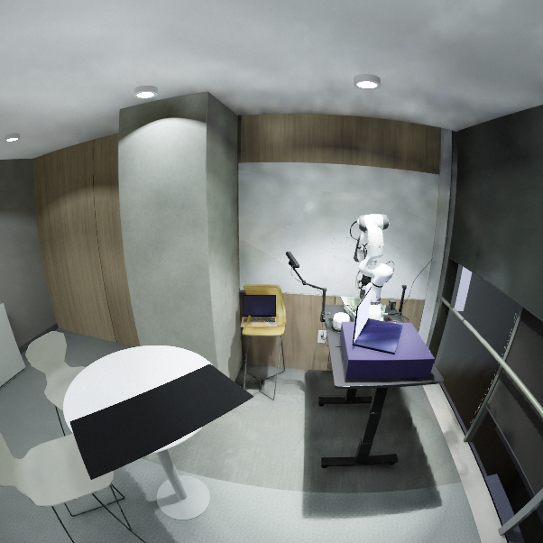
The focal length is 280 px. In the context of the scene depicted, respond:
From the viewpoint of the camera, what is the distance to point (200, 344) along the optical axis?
2.155 meters

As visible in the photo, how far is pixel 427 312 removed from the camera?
100.55 inches

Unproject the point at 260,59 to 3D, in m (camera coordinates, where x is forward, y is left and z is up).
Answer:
(1.136, 0.062, 1.054)

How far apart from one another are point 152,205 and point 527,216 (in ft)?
8.201

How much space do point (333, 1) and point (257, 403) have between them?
281.1cm

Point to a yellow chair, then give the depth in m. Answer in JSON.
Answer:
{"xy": [265, 288], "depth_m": 2.626}

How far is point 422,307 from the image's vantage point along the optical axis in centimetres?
254.6

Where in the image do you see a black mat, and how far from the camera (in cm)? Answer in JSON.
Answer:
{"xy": [161, 412], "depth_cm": 98.9}

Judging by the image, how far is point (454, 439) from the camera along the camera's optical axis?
69.44 inches

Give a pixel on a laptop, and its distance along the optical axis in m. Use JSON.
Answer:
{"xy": [373, 331], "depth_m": 1.558}

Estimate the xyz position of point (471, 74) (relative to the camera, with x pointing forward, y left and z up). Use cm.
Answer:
(89.8, -97.2, 97.3)

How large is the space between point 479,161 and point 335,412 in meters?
2.480

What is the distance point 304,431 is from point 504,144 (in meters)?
2.690

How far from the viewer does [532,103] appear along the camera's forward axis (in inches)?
35.72

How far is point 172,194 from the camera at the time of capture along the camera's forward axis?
1830 mm

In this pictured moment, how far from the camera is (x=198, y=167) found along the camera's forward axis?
5.739ft

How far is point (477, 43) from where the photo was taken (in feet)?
2.058

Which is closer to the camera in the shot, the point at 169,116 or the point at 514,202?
the point at 514,202

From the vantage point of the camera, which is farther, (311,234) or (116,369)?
(311,234)
